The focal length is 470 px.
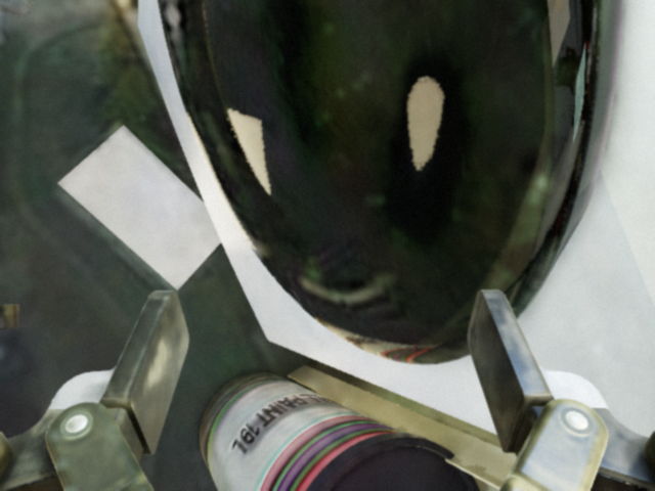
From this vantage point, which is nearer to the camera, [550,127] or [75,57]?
[550,127]

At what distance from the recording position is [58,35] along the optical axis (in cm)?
88.6

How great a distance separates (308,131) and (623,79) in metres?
0.244

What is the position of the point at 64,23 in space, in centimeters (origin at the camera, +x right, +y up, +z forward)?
(-50.1, 42.5, 89.2)

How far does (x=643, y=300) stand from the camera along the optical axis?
212mm

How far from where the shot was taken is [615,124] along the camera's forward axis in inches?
7.54

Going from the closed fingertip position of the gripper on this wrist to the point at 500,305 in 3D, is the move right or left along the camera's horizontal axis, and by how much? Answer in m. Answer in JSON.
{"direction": "right", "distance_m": 0.045}

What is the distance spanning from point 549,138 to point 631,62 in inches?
1.51

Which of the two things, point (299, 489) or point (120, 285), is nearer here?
point (299, 489)

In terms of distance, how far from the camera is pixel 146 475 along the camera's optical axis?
2.883 ft

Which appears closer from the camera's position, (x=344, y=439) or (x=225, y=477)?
(x=344, y=439)

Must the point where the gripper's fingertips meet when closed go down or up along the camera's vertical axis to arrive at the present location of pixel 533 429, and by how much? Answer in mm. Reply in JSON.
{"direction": "down", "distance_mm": 23}

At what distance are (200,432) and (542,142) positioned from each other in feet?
2.946

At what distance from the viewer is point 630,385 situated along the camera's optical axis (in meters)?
0.227

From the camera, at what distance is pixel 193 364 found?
0.932 meters

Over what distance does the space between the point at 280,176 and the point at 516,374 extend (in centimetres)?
39.5

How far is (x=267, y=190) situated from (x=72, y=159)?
1.789 feet

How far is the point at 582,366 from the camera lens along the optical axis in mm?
241

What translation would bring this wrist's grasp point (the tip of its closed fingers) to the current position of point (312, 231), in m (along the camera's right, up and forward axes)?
(-0.015, 0.027, 0.325)

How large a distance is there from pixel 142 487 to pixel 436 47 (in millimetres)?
221

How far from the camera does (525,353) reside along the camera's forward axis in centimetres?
10.9

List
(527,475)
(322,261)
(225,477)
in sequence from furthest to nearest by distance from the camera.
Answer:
1. (225,477)
2. (322,261)
3. (527,475)

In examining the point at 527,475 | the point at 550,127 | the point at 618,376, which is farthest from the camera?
the point at 618,376

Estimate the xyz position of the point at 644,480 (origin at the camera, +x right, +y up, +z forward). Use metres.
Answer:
(0.060, -0.044, 0.088)

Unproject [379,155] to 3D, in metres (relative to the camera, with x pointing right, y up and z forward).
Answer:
(0.036, 0.062, 0.322)

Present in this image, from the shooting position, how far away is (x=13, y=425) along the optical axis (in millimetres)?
801

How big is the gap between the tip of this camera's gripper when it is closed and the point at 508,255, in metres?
0.128
